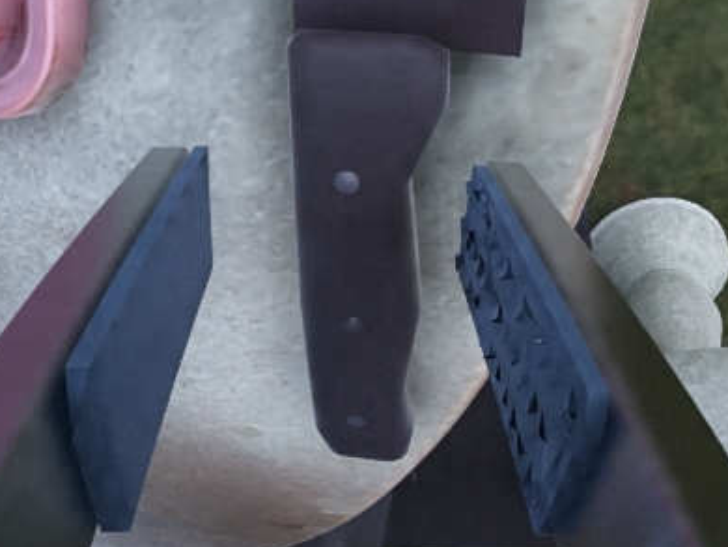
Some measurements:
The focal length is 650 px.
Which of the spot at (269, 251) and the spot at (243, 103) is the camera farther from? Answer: The spot at (269, 251)
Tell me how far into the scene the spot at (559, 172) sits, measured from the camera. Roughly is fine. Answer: Approx. 11 cm
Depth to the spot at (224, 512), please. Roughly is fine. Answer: Approx. 23 cm
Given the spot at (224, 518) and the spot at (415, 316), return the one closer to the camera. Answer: The spot at (415, 316)
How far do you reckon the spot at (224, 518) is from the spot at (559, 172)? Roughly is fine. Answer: Approx. 19 cm
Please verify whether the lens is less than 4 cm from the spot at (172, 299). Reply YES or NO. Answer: NO
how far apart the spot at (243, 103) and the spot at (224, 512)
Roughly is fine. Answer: Approx. 17 cm
